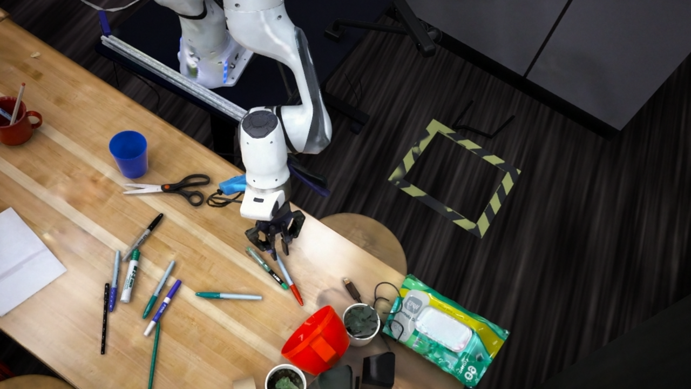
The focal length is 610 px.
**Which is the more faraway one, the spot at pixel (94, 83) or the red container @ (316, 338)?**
The spot at pixel (94, 83)

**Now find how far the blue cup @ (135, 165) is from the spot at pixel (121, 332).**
Roughly 0.4 meters

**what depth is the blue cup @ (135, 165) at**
Roughly 1.4 meters

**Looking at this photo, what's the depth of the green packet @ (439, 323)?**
Roughly 1.3 meters

